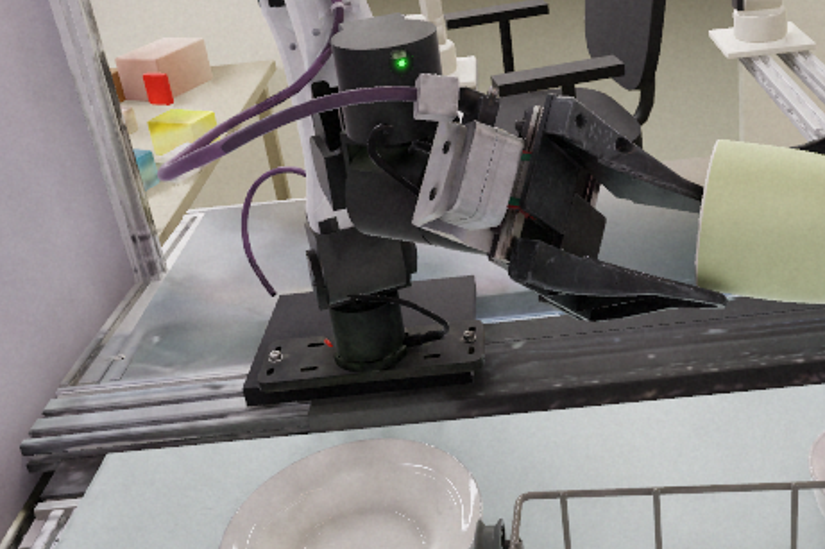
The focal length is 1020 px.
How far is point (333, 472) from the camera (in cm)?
76.2
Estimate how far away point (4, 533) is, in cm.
84.7
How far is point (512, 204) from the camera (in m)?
0.490
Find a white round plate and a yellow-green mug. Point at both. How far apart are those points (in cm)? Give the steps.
White round plate: pixel (333, 533), depth ≈ 73.9 cm
Yellow-green mug: pixel (747, 222), depth ≈ 50.6 cm
Difference across the image ≈ 34.7 cm
Depth difference = 73.9 - 50.6 = 23.3 cm
Distance = √(difference across the image² + depth difference²) = √(34.7² + 23.3²) = 41.8 cm
